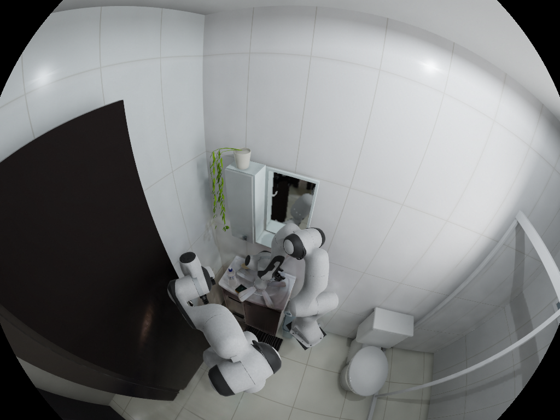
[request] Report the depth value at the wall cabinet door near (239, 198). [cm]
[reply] About 103.9 cm.
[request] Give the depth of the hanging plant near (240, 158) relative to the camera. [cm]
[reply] About 91.4 cm.
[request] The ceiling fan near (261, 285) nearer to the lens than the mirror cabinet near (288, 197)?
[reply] Nope.
